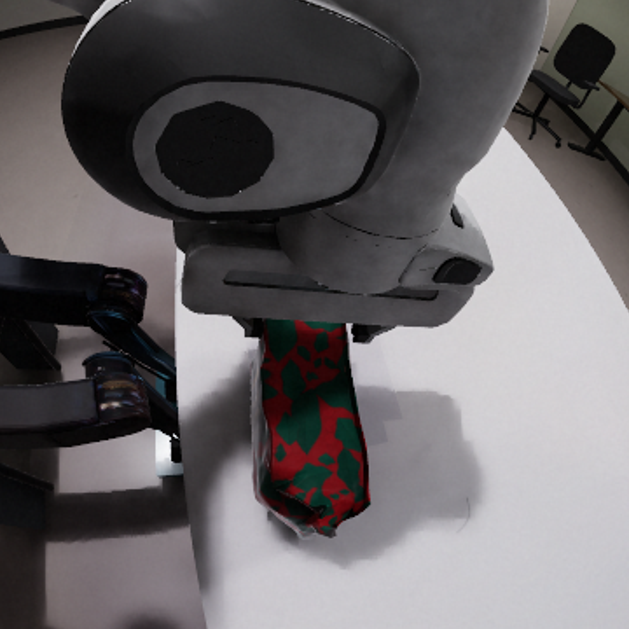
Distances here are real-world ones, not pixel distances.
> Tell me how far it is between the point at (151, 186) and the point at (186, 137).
2.0 cm
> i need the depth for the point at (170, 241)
139.6 cm
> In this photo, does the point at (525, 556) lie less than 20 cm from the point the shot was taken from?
no
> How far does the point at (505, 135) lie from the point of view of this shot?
83.5 cm
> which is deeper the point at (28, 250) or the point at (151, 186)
the point at (28, 250)
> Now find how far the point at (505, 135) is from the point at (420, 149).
92.3 cm
